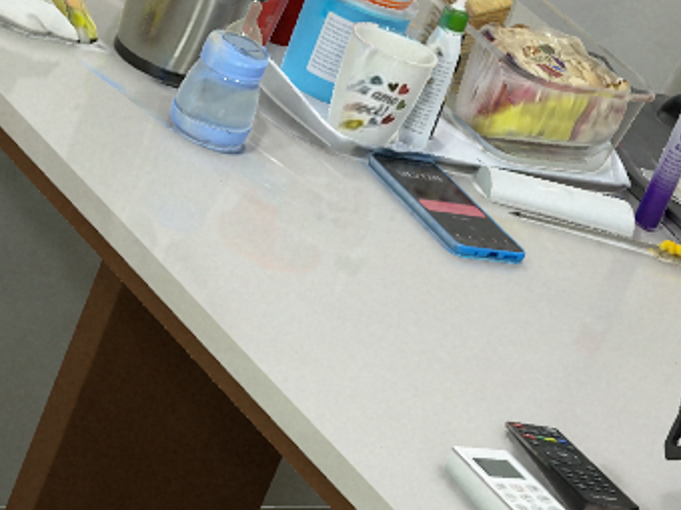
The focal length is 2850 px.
Input: Does the blue baby bottle at (201, 93) fall at a range of less than 1 meter from the camera?
Output: No.
Input: For this image, is the camera closer to the black remote at (615, 505) or not, when compared with the white cloth at (21, 5)?
Output: Yes.
Input: Tell me how far into the scene the surface at (81, 373) sits, measured from the camera.
Output: 2.87 meters.
Input: The surface at (103, 203) — depth?
Output: 2.31 meters.
Input: Find the distance between the surface at (105, 241) and the camera.
Output: 2.42 meters.
Input: how far past the surface at (619, 509) is the surface at (113, 431), depth-wise
Output: 0.83 meters.
